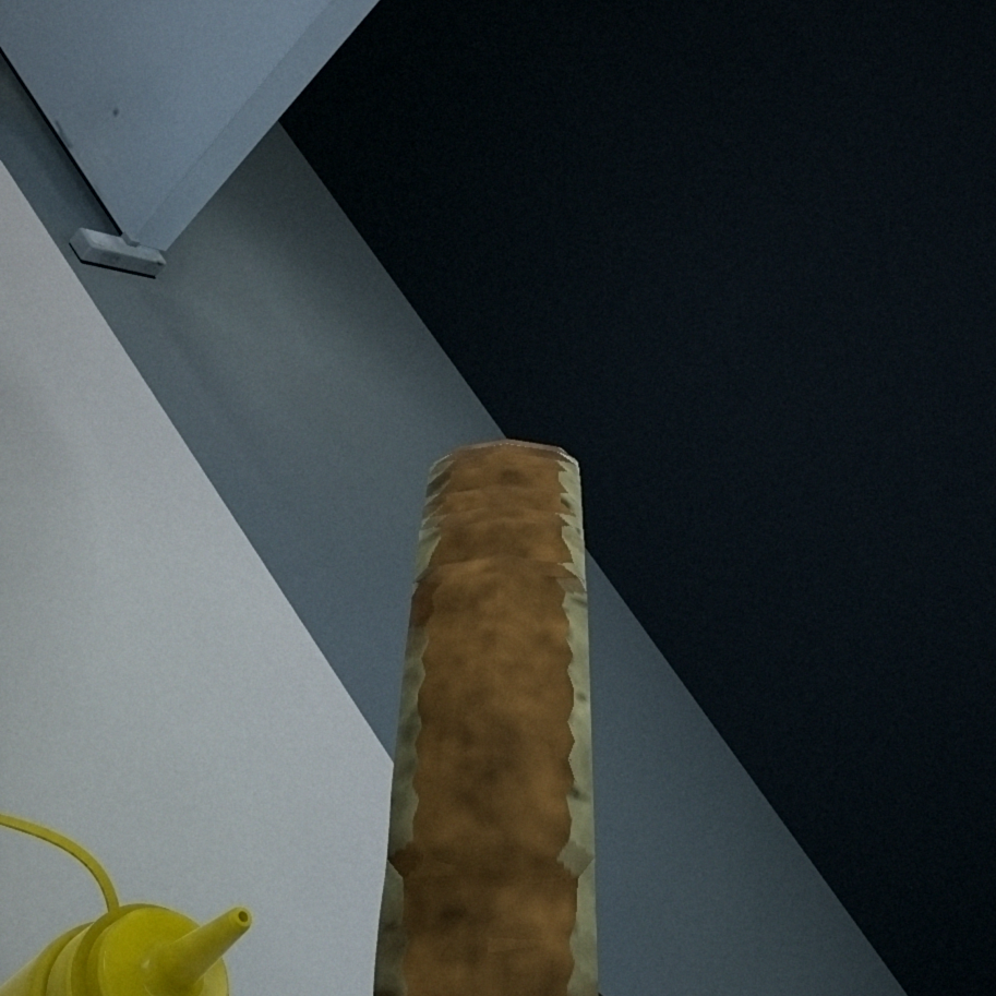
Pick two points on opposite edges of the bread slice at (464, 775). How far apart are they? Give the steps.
Physical size ≈ 2.0 cm
Endpoints: (392, 775), (592, 775)
Apparent size = 592 - 392 = 200 px
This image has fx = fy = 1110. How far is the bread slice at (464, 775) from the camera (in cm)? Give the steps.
Depth = focal length * physical size / apparent size = 1110 * 2.0 / 200 = 11.1 cm
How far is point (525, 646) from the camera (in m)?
0.119
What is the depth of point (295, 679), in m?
0.623
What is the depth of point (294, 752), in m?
0.584
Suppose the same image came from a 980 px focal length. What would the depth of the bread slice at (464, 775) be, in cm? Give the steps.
Depth = focal length * physical size / apparent size = 980 * 2.0 / 200 = 9.8 cm
